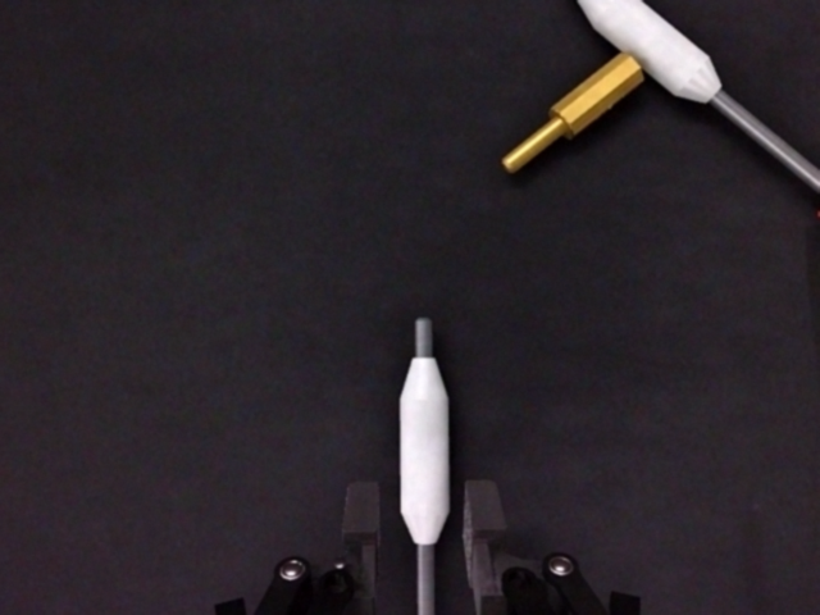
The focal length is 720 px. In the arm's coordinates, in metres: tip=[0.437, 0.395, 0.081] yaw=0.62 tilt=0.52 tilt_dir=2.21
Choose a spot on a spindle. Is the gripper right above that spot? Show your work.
Spindle: at (431, 488)
Where the gripper would land: (421, 506)
Error right in the picture ≈ 0.003 m
Error up in the picture ≈ 0.004 m
Picture right, in the arm's axes = (cos(yaw), sin(yaw)) = (cos(0.62), sin(0.62)) = (0.814, 0.581)
Picture up, in the arm's axes = (-sin(yaw), cos(yaw)) = (-0.581, 0.814)
Move = error right · picture right + error up · picture up = 0.003 · (0.814, 0.581) + 0.004 · (-0.581, 0.814) = (0.000, 0.005) m
Target = tip + move = (0.437, 0.395) + (0.000, 0.005) = (0.437, 0.400) m
Length of the move = √(0.000² + 0.005²) = 0.005 m
Lined up (within 0.02 m)? 0.005 < 0.02, so yes
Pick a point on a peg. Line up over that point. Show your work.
Peg: at (582, 115)
Where the gripper would land: (421, 506)
Error right in the picture ≈ 0.045 m
Error up in the picture ≈ 0.104 m
Picture right, in the arm's axes = (cos(yaw), sin(yaw)) = (cos(0.62), sin(0.62)) = (0.814, 0.581)
Picture up, in the arm's axes = (-sin(yaw), cos(yaw)) = (-0.581, 0.814)
Move = error right · picture right + error up · picture up = 0.045 · (0.814, 0.581) + 0.104 · (-0.581, 0.814) = (-0.024, 0.111) m
Target = tip + move = (0.437, 0.395) + (-0.024, 0.111) = (0.413, 0.506) m
Length of the move = √((-0.024)² + 0.111²) = 0.114 m
Lined up already (within 0.02 m)? 0.114 ≥ 0.02, so no
